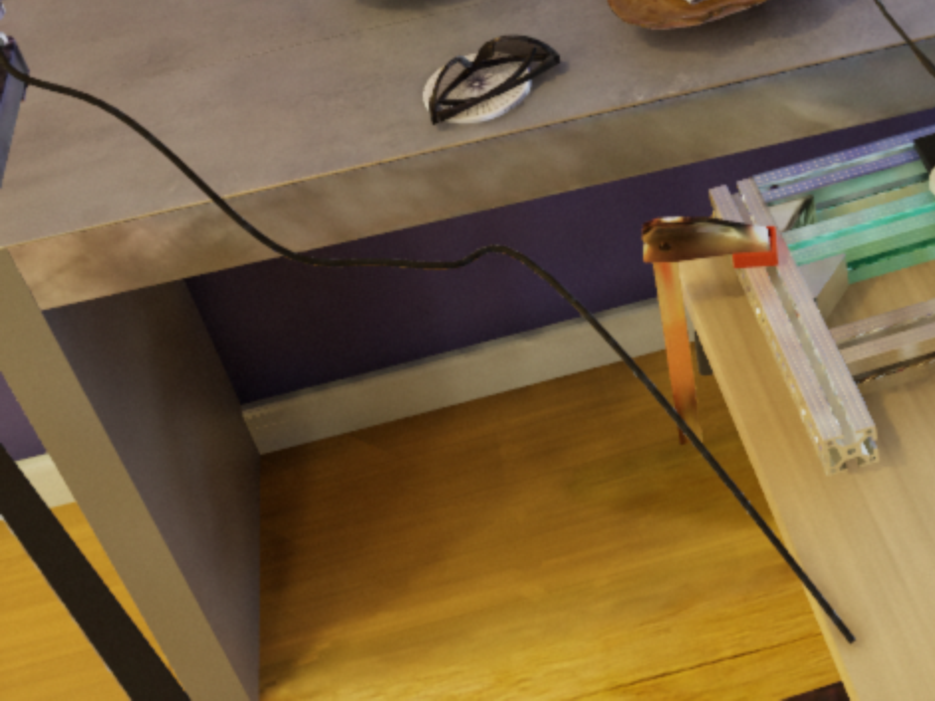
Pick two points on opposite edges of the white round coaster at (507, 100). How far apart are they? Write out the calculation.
Real span ≈ 7.1 cm
Edge pixels: (458, 123), (527, 92)
Apparent span = sqrt((527 - 458)^2 + (123 - 92)^2) = 76 px
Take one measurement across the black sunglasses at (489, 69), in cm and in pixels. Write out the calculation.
Real span ≈ 12.5 cm
Edge pixels: (429, 99), (546, 43)
Apparent span = sqrt((546 - 429)^2 + (99 - 43)^2) = 130 px
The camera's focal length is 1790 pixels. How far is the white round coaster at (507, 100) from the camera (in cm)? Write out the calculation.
Depth = focal length * real span / apparent span = 1790 * 7.1 / 76 = 167.2 cm
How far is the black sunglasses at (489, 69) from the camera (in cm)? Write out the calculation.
Depth = focal length * real span / apparent span = 1790 * 12.5 / 130 = 172.1 cm
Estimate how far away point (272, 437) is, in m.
2.455
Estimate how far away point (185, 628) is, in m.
2.022
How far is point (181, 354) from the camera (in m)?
2.173
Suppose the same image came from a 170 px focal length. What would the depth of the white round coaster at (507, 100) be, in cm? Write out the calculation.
Depth = focal length * real span / apparent span = 170 * 7.1 / 76 = 15.9 cm
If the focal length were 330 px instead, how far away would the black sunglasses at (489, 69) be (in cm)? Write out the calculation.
Depth = focal length * real span / apparent span = 330 * 12.5 / 130 = 31.7 cm
